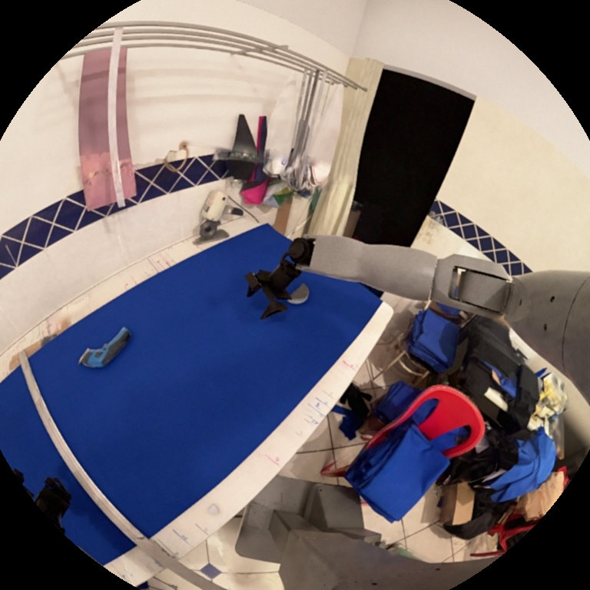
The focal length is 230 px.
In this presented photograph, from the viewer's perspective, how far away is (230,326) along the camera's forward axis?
70.6 centimetres

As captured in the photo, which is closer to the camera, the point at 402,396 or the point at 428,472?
the point at 428,472

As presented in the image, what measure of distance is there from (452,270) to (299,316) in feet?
1.738

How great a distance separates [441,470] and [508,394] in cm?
64.9

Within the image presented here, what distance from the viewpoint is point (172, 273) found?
80.9cm

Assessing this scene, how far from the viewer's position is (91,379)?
0.454 metres

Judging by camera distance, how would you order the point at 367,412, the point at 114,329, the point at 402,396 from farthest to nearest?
the point at 367,412, the point at 402,396, the point at 114,329

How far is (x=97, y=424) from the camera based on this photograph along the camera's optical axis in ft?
1.250

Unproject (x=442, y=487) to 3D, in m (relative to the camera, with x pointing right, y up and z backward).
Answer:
(1.047, -1.370, -0.976)

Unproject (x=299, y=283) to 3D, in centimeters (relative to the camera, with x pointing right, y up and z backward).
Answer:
(2.0, 4.4, -90.5)

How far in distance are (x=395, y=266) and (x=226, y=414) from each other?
526 millimetres

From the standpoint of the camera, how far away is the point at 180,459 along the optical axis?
404 millimetres

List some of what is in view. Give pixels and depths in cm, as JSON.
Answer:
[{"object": "red plastic chair", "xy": [464, 409], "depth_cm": 72.7}, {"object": "round blade cutting machine", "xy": [207, 230], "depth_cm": 96.9}, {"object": "black fabric scraps", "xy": [362, 399], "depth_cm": 148.3}]

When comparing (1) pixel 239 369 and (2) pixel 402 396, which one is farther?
(2) pixel 402 396

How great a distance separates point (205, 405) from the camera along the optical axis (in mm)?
518

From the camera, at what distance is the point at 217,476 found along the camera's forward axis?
39.8cm

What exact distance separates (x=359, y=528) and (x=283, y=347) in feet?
2.832

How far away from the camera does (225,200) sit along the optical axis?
91.5cm
